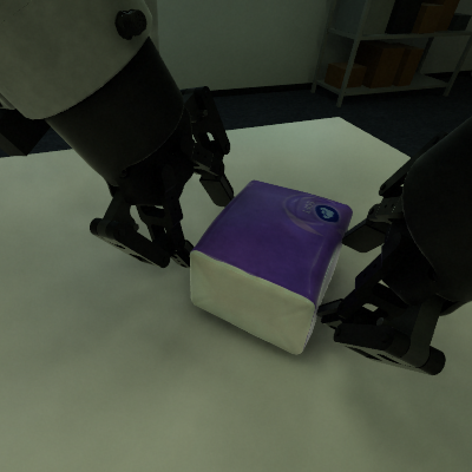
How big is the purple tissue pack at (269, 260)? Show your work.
Actual span ≈ 11.1 cm
Opposite edges: (202, 236), (329, 282)
Apparent span = √((329 − 202)² + (282 − 236)²) = 135 px
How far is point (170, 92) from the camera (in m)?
0.191
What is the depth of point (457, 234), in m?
0.125
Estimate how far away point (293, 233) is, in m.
0.257
